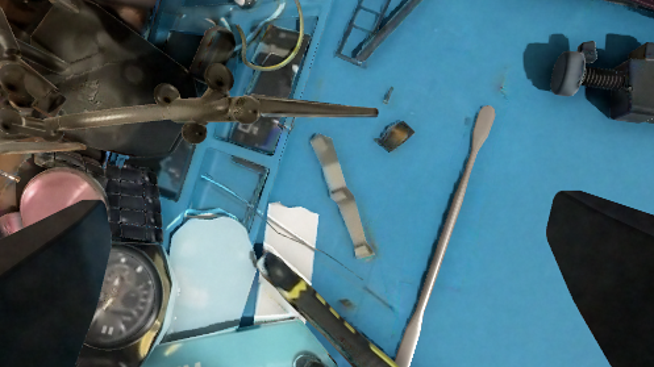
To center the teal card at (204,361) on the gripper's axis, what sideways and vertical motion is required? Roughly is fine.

4cm to the left; 14cm down

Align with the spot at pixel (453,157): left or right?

right

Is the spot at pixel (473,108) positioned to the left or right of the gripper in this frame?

right

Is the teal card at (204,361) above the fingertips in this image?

no

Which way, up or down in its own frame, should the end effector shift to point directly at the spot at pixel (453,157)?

down

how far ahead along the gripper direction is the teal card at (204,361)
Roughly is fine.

11cm

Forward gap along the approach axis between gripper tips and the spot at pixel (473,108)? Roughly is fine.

17cm

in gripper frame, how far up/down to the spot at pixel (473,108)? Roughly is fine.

3cm down

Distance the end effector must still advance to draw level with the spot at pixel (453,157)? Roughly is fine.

16cm

